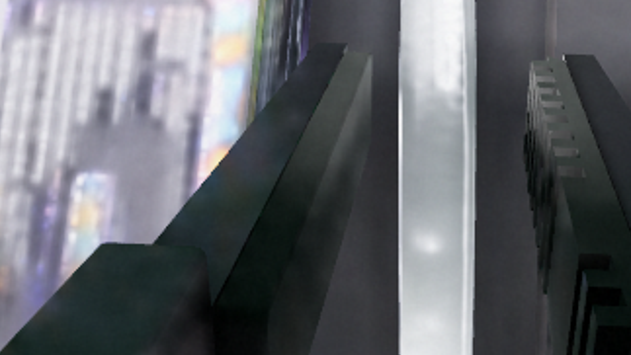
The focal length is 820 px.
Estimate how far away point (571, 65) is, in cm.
9.0
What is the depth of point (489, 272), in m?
0.13
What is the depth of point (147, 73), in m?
0.11
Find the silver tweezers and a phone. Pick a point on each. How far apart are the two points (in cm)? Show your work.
Silver tweezers: pixel (448, 215), depth ≈ 12.6 cm
Phone: pixel (301, 4), depth ≈ 12.4 cm
Difference in the image plane ≈ 3.9 cm
Depth difference = 12.6 - 12.4 = 0.2 cm
Total distance = √(difference in the image plane² + depth difference²) = √(3.9² + 0.2²) = 3.9 cm
